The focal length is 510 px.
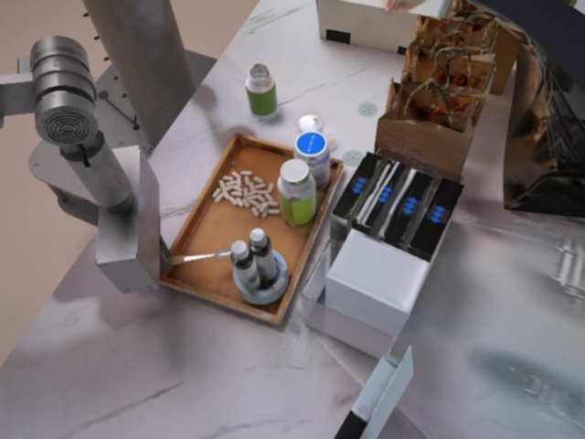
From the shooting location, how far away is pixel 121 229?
0.547 meters

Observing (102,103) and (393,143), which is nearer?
(393,143)

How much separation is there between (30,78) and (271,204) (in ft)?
1.327

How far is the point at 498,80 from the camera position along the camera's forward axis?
864 mm

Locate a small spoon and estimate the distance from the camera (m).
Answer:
(224, 252), 0.710 m

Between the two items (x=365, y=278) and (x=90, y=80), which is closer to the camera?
(x=90, y=80)

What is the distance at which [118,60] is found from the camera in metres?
1.021

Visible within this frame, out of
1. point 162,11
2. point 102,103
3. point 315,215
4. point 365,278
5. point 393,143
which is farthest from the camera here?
point 102,103

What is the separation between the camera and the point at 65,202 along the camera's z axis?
1406 millimetres

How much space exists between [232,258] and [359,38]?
54.0 cm

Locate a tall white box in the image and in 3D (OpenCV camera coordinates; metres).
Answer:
(374, 289), at (0.084, 0.072, 0.523)

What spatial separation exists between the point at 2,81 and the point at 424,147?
513 millimetres

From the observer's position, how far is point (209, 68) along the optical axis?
1.416m

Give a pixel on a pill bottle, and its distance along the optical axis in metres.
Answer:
(295, 202), 0.711 metres

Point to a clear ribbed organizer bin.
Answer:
(351, 334)

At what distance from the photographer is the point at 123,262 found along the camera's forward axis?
20.96 inches

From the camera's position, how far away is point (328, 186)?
804 millimetres

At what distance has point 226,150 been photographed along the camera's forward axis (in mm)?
832

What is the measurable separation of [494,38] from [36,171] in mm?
1075

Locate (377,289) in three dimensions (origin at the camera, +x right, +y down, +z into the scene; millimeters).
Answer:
(88, 72, 523)

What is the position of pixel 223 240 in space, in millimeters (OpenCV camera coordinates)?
(-104, 31, 765)
